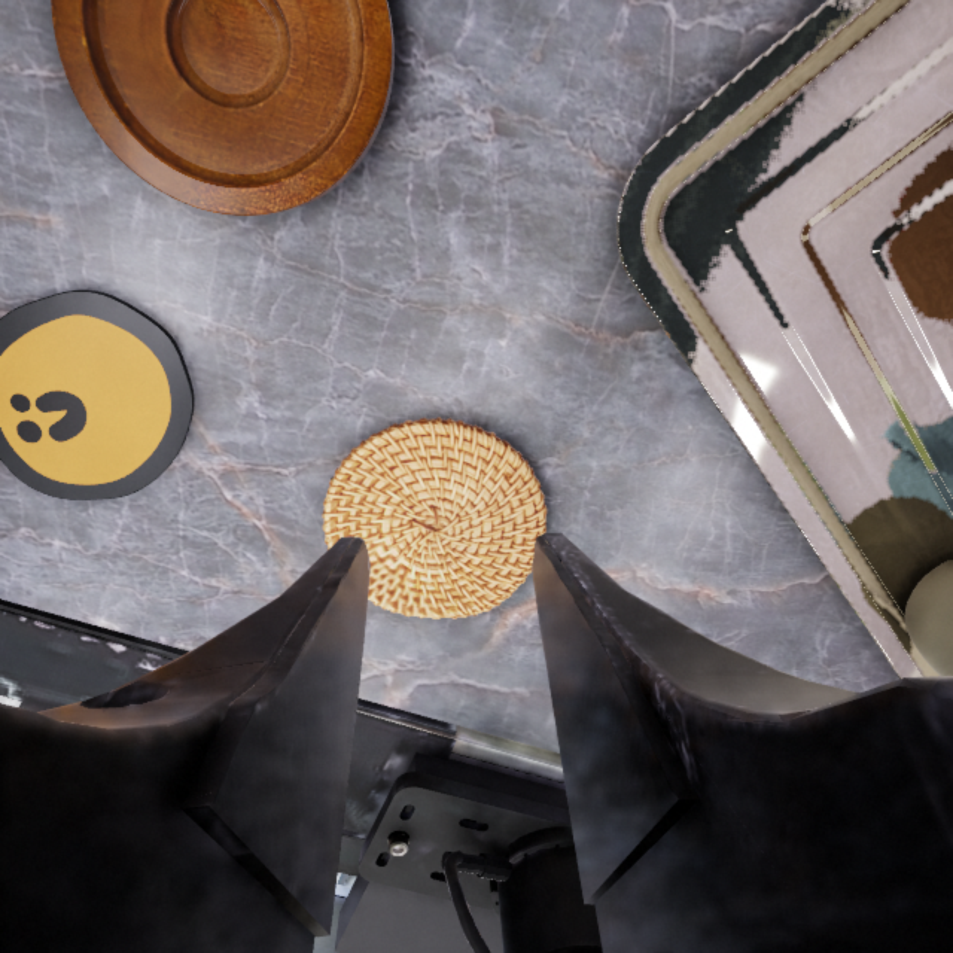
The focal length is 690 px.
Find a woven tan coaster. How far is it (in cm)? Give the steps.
Pixel: (447, 511)
Opposite edges: (324, 518), (546, 518)
Apparent size = 546 - 324 = 222 px
Actual size: about 9.8 cm
Depth = focal length * actual size / apparent size = 690 * 9.8 / 222 = 30.5 cm
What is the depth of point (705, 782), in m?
0.06
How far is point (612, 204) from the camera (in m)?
0.27
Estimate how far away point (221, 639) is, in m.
0.09
